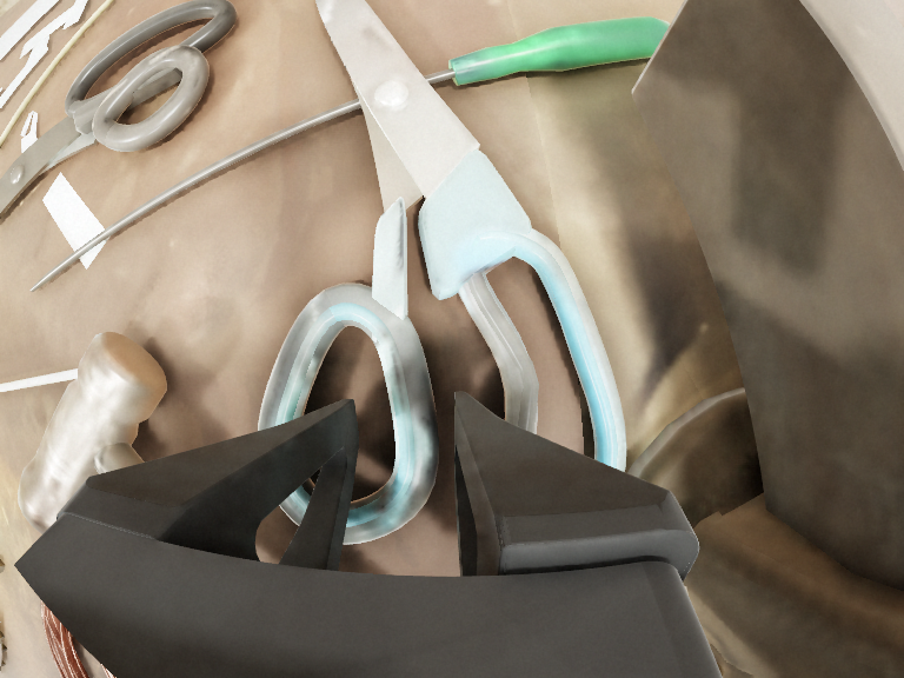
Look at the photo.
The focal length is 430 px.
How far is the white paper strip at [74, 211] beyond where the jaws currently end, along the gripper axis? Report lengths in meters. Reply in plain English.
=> 0.040 metres from the fingertips.
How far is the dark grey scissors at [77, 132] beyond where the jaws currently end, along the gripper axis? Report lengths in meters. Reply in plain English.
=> 0.052 metres from the fingertips.
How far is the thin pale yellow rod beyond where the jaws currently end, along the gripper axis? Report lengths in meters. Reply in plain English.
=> 0.105 metres from the fingertips.
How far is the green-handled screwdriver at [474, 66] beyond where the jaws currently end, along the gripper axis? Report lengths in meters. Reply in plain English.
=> 0.048 metres from the fingertips.
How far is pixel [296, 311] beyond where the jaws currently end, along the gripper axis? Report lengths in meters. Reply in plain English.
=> 0.018 metres from the fingertips.
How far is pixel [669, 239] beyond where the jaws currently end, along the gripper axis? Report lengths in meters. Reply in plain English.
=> 0.034 metres from the fingertips.
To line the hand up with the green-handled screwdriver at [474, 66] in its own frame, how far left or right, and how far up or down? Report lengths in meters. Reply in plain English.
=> Go 0.020 metres right and 0.097 metres up.
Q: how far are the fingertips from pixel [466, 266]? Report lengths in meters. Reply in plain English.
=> The fingertips are 0.043 metres from pixel [466, 266].
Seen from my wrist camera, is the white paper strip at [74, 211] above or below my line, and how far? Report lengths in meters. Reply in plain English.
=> I'd say 0.063 metres up.
